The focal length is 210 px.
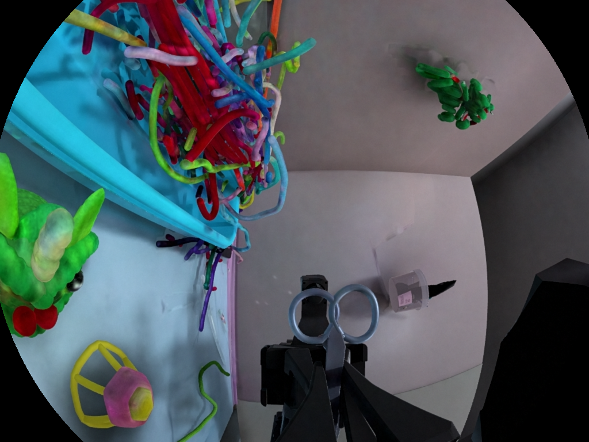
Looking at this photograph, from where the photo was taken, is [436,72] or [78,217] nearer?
[78,217]

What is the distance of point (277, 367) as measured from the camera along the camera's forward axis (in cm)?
15.0

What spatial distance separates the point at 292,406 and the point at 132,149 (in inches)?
10.18

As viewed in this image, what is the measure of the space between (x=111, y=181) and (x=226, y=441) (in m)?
2.00

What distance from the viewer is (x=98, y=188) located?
9.8 cm

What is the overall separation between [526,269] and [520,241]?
227mm

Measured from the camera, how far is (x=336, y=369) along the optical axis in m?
0.09

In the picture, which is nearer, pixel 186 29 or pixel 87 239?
pixel 87 239

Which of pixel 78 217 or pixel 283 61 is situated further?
pixel 283 61

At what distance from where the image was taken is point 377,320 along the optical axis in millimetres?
95

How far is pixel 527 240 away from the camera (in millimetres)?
868

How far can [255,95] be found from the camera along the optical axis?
0.437ft

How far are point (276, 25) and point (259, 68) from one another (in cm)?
12.4

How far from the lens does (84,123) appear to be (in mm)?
82

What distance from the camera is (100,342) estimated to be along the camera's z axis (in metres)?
0.09

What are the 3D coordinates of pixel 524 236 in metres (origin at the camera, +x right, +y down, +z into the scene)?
(1.751, 0.116, 0.901)

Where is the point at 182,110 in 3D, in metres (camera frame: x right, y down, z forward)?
(-0.110, -0.109, 0.166)
